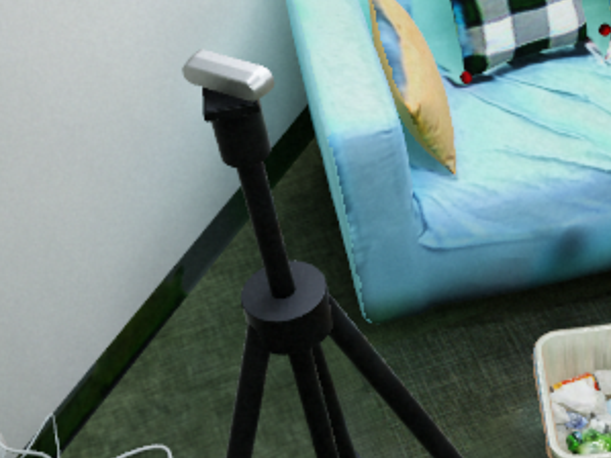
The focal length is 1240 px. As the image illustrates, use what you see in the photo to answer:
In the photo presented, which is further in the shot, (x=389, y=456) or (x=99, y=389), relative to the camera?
(x=99, y=389)

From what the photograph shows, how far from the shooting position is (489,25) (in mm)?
2996

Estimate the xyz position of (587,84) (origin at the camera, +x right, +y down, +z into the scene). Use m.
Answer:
(0.676, -0.346, 2.967)

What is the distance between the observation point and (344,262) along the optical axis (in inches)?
129.52

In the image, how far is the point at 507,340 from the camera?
9.760 feet

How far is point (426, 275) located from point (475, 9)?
2.159 feet

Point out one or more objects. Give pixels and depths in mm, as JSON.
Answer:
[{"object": "tripod", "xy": [231, 86], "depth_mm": 1094}, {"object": "crumpled white paper", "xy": [560, 397], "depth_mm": 2395}, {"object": "yellow pillow", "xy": [397, 54], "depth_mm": 2811}]

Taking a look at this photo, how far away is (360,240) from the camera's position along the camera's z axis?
277.7cm

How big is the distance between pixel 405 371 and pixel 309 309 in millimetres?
1743

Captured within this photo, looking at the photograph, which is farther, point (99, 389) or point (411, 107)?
point (99, 389)

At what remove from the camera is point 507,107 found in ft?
9.713

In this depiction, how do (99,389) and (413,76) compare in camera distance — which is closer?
(413,76)

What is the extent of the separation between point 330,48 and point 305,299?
1.651 m

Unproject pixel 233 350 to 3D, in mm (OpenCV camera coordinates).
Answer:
(-178, 304, 3118)

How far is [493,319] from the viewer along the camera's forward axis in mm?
3035

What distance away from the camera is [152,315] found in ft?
10.467

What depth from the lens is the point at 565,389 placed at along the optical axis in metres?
2.403

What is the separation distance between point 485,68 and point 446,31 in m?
0.236
